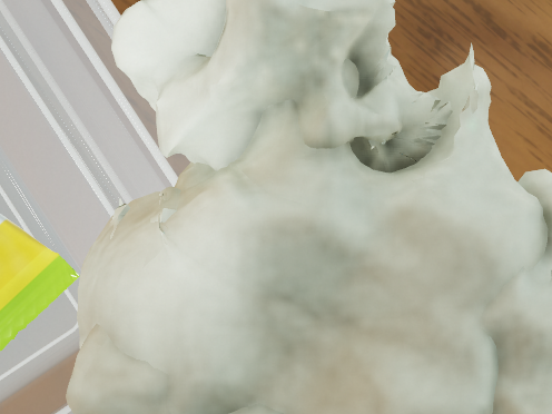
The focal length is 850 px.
The image puts point 392,311 at a depth of 7 cm.
The camera is separated from the white crumpled paper waste at pixel 342,272 by 7 cm.
Given point 490,33 and point 276,66, the farther one from the lens is point 490,33.
The scene depth at point 394,167 is 8 cm.
Point 377,400 has a depth from the camera of 7 cm.
Point 248,321 is at a depth of 7 cm.
Point 383,116 appears at a camera distance of 8 cm.
